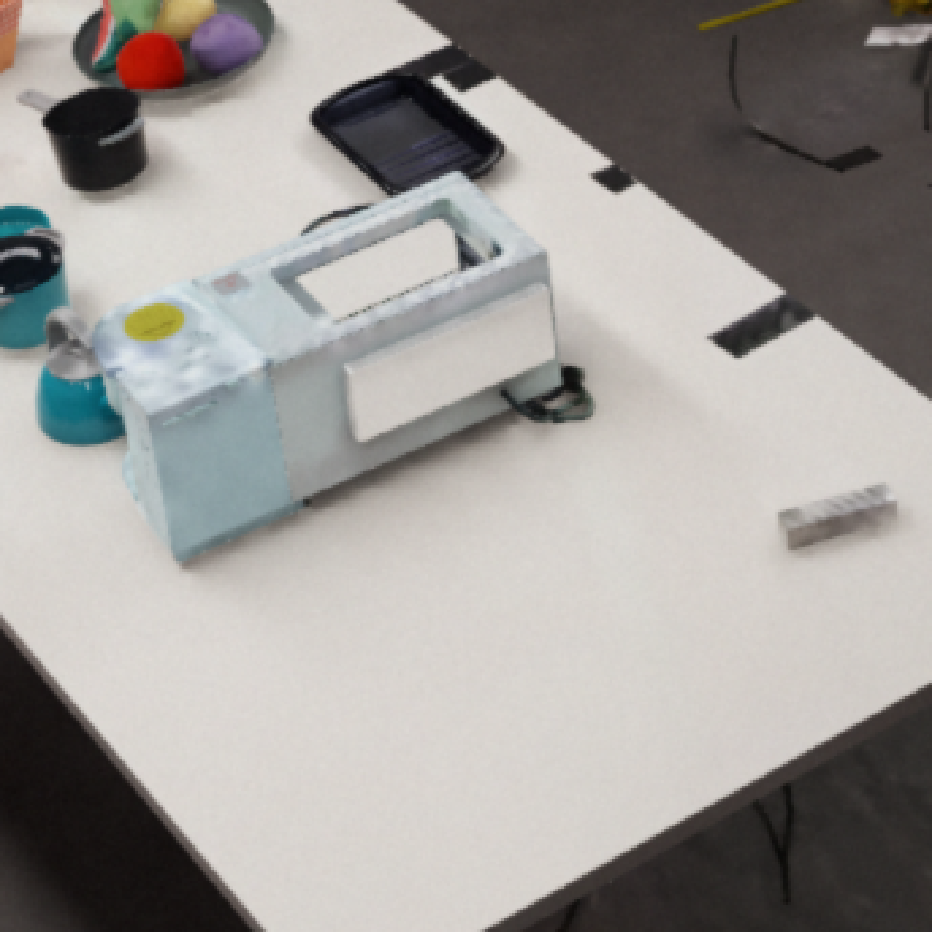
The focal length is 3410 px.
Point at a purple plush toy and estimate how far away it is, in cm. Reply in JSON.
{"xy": [226, 55], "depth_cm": 407.6}
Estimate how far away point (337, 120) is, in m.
4.002
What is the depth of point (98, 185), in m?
3.938
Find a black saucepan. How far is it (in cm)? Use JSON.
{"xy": [90, 163], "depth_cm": 392.2}
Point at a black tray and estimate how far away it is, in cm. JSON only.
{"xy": [386, 112], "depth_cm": 400.8}
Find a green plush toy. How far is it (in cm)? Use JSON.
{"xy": [134, 9], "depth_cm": 409.1}
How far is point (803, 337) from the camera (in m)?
3.571
